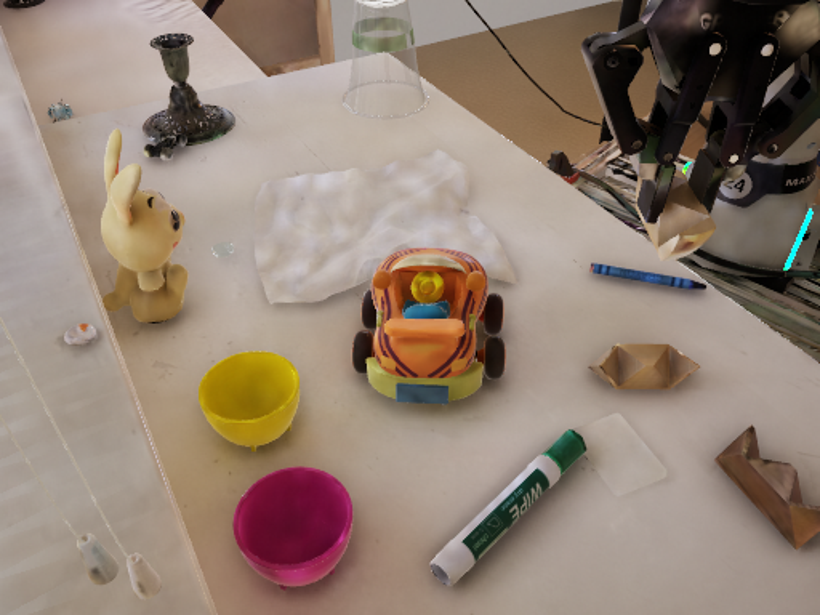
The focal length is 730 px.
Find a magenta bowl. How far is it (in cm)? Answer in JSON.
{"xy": [274, 511], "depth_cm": 38.8}
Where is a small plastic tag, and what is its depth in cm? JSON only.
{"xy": [628, 460], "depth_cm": 42.4}
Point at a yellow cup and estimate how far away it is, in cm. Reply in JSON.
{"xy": [245, 385], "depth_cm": 45.7}
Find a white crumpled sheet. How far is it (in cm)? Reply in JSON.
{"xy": [306, 237], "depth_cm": 59.1}
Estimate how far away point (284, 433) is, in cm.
44.3
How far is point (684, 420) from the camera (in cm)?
44.9
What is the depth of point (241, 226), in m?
0.61
